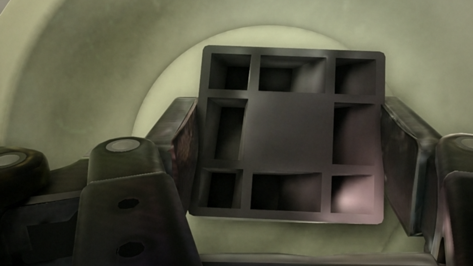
How far should the jaws open to grab the dark square block? Reply in plain English.
=> Looks like 4.7cm.
How far away does the dark square block sit from the point where this was shot? Reply in plain English.
=> It's 11.0cm away.
